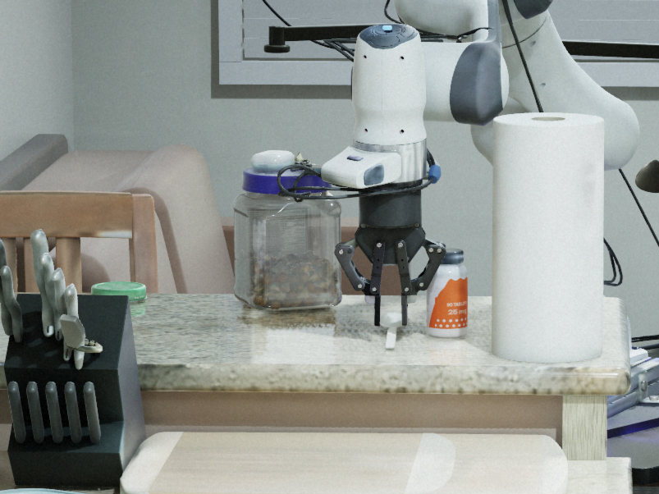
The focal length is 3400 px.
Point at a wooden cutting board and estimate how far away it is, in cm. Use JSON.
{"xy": [469, 479], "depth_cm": 376.4}
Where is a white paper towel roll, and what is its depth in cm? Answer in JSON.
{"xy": [534, 285], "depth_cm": 396.8}
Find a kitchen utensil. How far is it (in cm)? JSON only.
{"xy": [57, 436], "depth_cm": 379.2}
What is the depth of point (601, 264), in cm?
401.0
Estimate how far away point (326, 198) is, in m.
3.997
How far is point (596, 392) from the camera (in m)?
3.957
